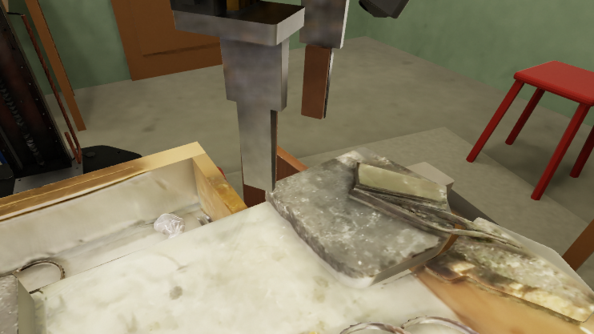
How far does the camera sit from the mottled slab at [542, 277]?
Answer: 233 mm
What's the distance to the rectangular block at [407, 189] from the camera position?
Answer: 274 mm
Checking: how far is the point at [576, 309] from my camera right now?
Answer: 216 mm
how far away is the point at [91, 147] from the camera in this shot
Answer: 1118 mm
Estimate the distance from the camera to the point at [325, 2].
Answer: 200 mm
